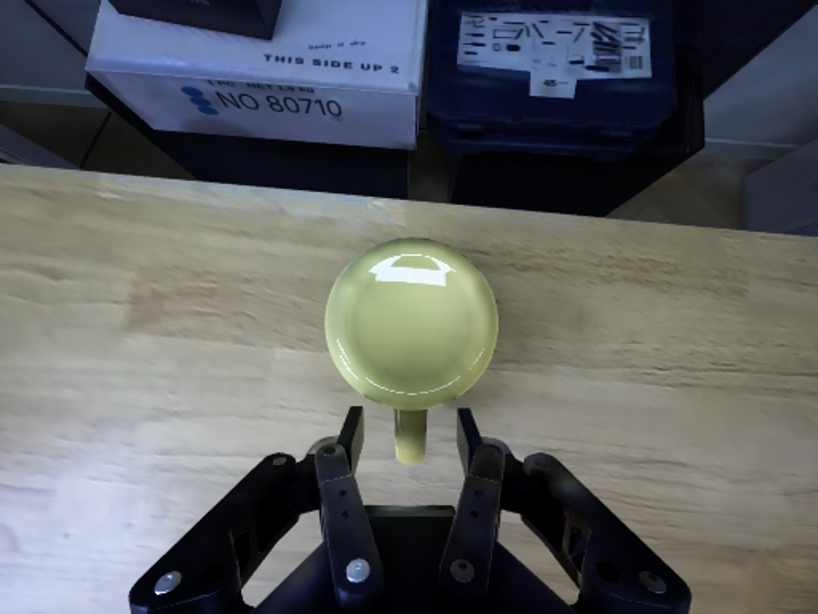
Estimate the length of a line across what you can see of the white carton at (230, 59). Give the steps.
Physical span ~ 42.6 cm
Edges: (89, 49), (423, 75)
Span in the image = sqrt((423 - 89)**2 + (75 - 49)**2) = 335 px
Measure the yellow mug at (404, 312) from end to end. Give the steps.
Physical span ~ 8.2 cm
Edges: (364, 251), (459, 396)
Span in the image = sqrt((459 - 364)**2 + (396 - 251)**2) = 173 px
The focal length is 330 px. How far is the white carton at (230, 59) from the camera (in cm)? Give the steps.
Depth = focal length * physical span / span in the image = 330 * 42.6 / 335 = 42.0 cm
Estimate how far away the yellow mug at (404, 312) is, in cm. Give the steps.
Depth = focal length * physical span / span in the image = 330 * 8.2 / 173 = 15.6 cm
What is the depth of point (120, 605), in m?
0.22
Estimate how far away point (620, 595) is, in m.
0.08
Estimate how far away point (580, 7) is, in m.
0.52
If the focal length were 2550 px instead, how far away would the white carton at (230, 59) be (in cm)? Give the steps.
Depth = focal length * physical span / span in the image = 2550 * 42.6 / 335 = 324.3 cm
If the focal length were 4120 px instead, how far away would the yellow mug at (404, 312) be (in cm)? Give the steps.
Depth = focal length * physical span / span in the image = 4120 * 8.2 / 173 = 195.3 cm
